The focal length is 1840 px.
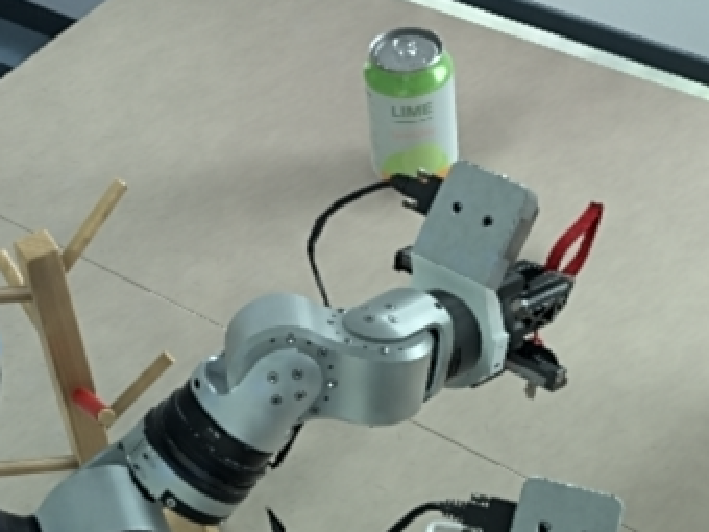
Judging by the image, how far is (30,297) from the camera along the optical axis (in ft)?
3.295

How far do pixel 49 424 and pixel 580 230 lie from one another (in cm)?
42.3

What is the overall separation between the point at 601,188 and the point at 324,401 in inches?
21.46

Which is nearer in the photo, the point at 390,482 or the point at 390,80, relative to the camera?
the point at 390,482

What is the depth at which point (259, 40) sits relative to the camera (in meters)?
1.590

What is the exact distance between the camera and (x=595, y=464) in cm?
120.6

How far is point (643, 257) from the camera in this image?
1348 millimetres

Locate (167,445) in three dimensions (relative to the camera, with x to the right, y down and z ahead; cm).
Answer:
(-9.4, 9.0, 91.9)

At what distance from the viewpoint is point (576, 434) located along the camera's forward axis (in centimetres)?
122.6

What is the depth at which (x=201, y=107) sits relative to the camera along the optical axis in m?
1.527

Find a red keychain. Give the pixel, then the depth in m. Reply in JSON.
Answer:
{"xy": [593, 211], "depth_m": 1.064}

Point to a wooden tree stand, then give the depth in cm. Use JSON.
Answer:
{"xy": [59, 339], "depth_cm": 102.6}

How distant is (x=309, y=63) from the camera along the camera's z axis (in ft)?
5.114

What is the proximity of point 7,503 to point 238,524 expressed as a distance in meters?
0.161

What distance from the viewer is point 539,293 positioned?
102.3cm

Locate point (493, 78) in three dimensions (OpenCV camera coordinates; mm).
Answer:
(112, -152, 1522)

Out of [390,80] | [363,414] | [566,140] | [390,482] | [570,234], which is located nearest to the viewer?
[363,414]

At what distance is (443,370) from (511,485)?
0.269m

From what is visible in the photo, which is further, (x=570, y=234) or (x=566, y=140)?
(x=566, y=140)
